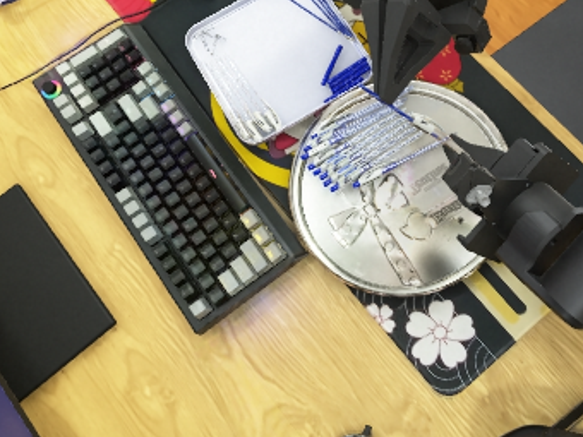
Is the separation between the white rectangular tray near [266, 36] and the camera under 50 centimeters?
Answer: No
Is the separation between the round metal tray near [405, 218] and the camera under 100 centimeters?
Answer: Yes
Is the separation between the keyboard near [117, 98] and the camera under 40 centimeters?
Answer: No
Is the separation between pixel [441, 348] and the camera under 100 centimeters?
Answer: Yes
Is the separation between pixel [407, 307] and the camera under 130 centimeters?
Answer: Yes
Is the separation between pixel [42, 151] and the camera under 200 centimeters?
Answer: Yes
